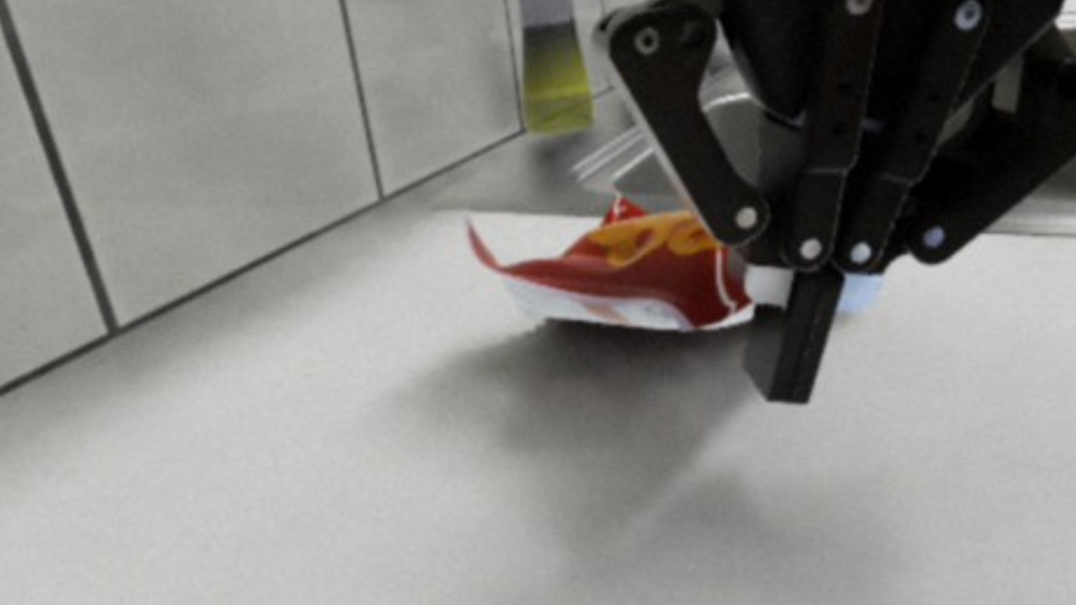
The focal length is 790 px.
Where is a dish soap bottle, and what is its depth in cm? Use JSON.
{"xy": [552, 54], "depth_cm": 63.0}
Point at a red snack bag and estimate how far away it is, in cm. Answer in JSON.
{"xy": [647, 286], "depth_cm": 23.4}
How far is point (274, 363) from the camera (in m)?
0.321
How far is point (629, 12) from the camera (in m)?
0.173
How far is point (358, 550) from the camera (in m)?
0.209
